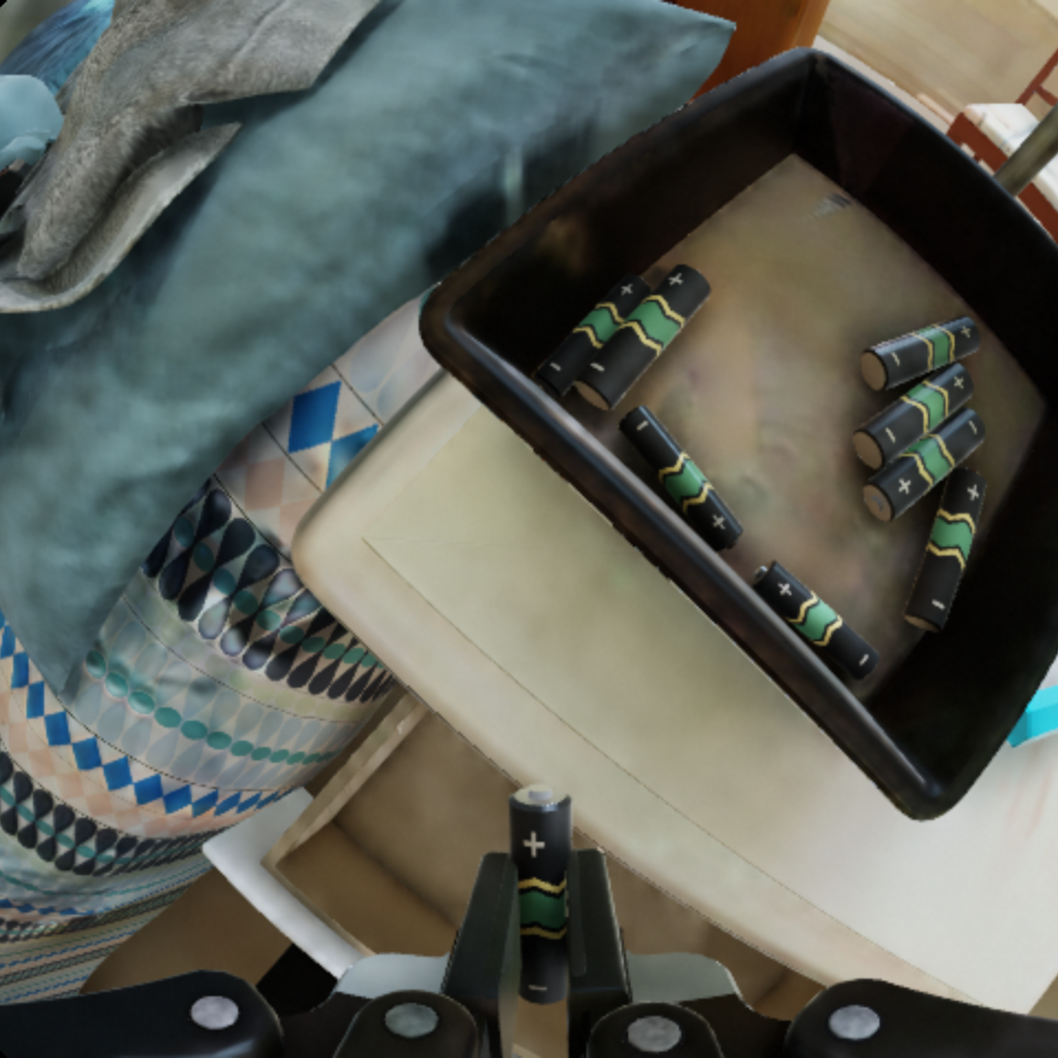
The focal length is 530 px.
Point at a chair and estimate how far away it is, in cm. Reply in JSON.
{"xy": [1056, 208], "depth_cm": 55.4}
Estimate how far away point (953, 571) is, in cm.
11.6
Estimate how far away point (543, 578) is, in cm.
16.3
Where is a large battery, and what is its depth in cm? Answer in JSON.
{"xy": [873, 444], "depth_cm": 12.4}
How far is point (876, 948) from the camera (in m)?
0.137
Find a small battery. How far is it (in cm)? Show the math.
Location: (671, 459)
Edge pixels: (629, 412), (735, 546)
Apparent size = sqrt((735 - 629)^2 + (546 - 412)^2) = 171 px
Physical size ≈ 4.3 cm
Distance = focal length * physical size / apparent size = 530 * 4.3 / 171 = 13.3 cm
